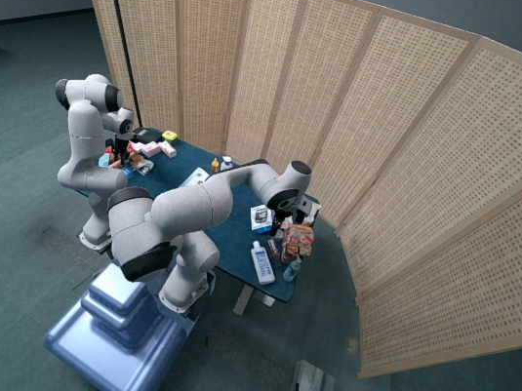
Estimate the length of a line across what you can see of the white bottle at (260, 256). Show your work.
Real size ≈ 21.7 cm
Edges: (256, 241), (267, 283)
Size in the image = sqrt((267 - 256)^2 + (283 - 241)^2) = 43 px
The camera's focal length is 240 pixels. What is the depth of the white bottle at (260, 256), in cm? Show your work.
Distance = focal length * real size / size in the image = 240 * 21.7 / 43 = 121.1 cm
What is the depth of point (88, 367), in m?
1.11
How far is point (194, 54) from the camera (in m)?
1.99
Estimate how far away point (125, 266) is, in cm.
48.5
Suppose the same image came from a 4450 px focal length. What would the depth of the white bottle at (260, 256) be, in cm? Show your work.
Distance = focal length * real size / size in the image = 4450 * 21.7 / 43 = 2245.7 cm
